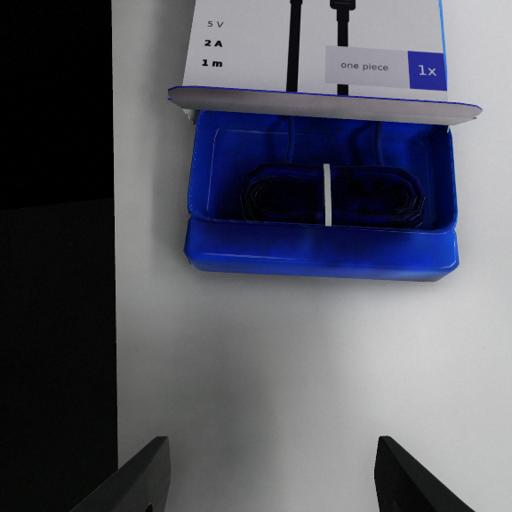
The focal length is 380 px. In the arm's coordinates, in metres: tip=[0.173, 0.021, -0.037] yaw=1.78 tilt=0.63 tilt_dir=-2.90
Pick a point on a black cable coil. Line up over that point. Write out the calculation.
Black cable coil: pixel (275, 186)
Going straight down, the gripper lands at: (275, 438)
Offset right in the image ≈ -0.004 m
Offset up in the image ≈ 0.089 m
Image right, in the arm's axes = (cos(yaw), sin(yaw)) = (cos(1.78), sin(1.78)) = (-0.208, 0.978)
Image up, in the arm's axes = (-sin(yaw), cos(yaw)) = (-0.978, -0.208)
Move = offset right × image right + offset up × image up = -0.004 × (-0.208, 0.978) + 0.089 × (-0.978, -0.208) = (-0.086, -0.022) m
Goal = tip + move = (0.173, 0.021) + (-0.086, -0.022) = (0.087, -0.001) m
Distance to move = √((-0.086)² + (-0.022)²) = 0.089 m
Lined up before the move (within 0.02 m)? 0.089 ≥ 0.02, so no
